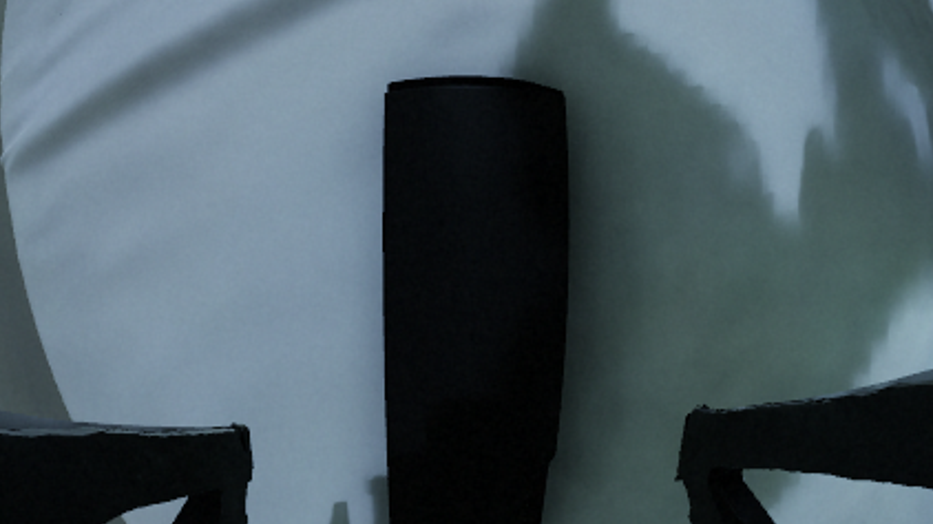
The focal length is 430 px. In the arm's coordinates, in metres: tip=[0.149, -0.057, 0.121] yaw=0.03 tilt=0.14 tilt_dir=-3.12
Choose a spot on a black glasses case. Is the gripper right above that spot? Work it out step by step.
Black glasses case: at (509, 279)
Going straight down, the gripper lands at: (480, 385)
Error right in the picture: about 0.007 m
Error up in the picture: about 0.028 m
Picture right, in the arm's axes = (cos(yaw), sin(yaw)) = (cos(0.03), sin(0.03)) = (1.000, 0.030)
Picture up, in the arm's axes = (-sin(yaw), cos(yaw)) = (-0.030, 1.000)
Move = error right * picture right + error up * picture up = 0.007 * (1.000, 0.030) + 0.028 * (-0.030, 1.000) = (0.006, 0.028) m
New position = tip + move = (0.149, -0.057) + (0.006, 0.028) = (0.155, -0.029) m
Distance to move = sqrt(0.006^2 + 0.028^2) = 0.029 m
Lined up (within 0.02 m)? 0.029 >= 0.02, so no
